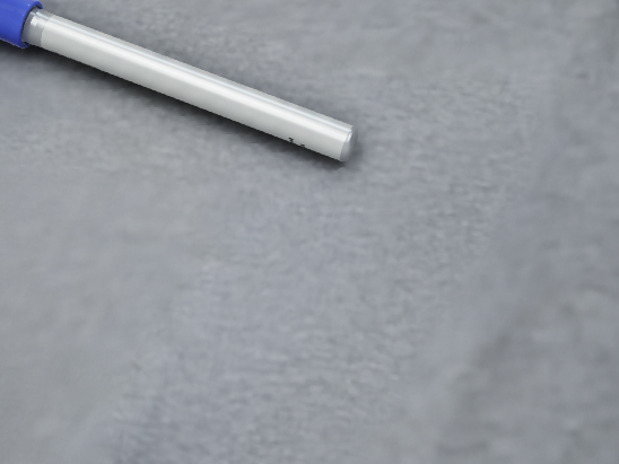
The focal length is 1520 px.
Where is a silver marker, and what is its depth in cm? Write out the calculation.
Position in the image: (230, 94)
Endpoints: (183, 101), (195, 67)
Apparent span = √((195 − 183)² + (101 − 67)²) = 36 px
Physical span ≈ 1.2 cm
Distance from the camera = focal length × physical span ÷ apparent span = 1520 × 1.2 ÷ 36 = 50.7 cm
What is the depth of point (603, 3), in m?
0.504
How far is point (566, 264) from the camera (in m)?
0.470
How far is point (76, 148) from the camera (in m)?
0.505
